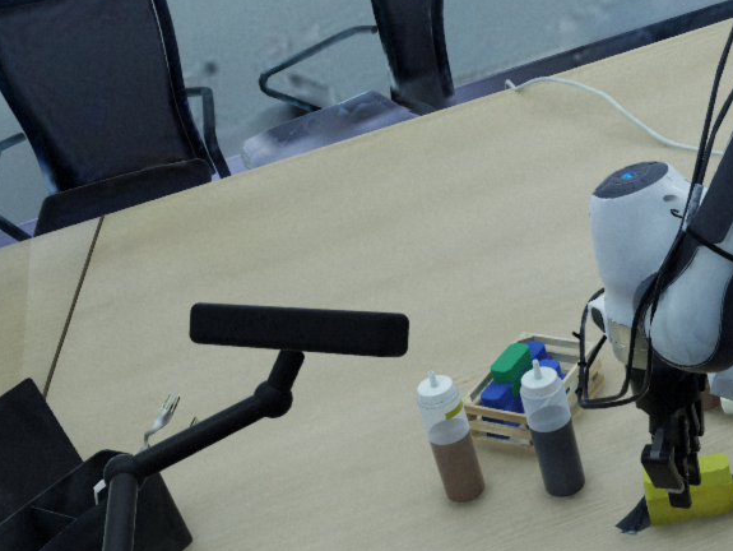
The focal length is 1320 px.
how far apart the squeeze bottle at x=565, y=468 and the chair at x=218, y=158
1.82 m
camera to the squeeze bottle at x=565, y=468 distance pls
1.45 m
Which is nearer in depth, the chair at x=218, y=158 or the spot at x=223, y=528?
The spot at x=223, y=528
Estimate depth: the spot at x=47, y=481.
1.74 m
